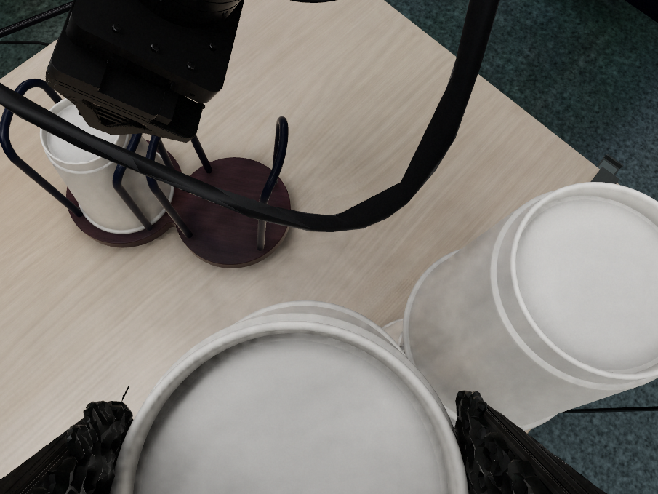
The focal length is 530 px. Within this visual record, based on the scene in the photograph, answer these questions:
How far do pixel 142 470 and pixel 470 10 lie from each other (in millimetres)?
105

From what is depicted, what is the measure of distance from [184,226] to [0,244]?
180 mm

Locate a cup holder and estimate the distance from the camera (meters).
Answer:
[221, 239], 0.483 meters

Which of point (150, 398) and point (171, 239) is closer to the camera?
point (150, 398)

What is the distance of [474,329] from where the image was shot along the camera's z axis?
17.9 centimetres

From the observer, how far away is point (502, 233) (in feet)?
0.55

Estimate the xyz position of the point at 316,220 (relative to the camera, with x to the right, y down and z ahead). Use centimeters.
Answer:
(-0.4, -0.9, 16.9)

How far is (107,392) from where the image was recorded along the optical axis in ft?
1.48

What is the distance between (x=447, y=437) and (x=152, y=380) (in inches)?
16.23

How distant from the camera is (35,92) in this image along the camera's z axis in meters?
0.54

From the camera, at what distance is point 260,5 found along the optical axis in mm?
584

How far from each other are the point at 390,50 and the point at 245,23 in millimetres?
159

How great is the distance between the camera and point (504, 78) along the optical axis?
4.375 ft

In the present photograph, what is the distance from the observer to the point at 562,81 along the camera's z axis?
1338mm

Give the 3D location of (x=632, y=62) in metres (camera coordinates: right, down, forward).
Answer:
(0.776, -0.473, 1.366)

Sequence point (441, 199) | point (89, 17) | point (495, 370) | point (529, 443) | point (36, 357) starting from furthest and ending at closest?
point (441, 199), point (36, 357), point (89, 17), point (495, 370), point (529, 443)

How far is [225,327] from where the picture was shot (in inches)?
18.60

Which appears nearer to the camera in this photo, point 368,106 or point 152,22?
point 152,22
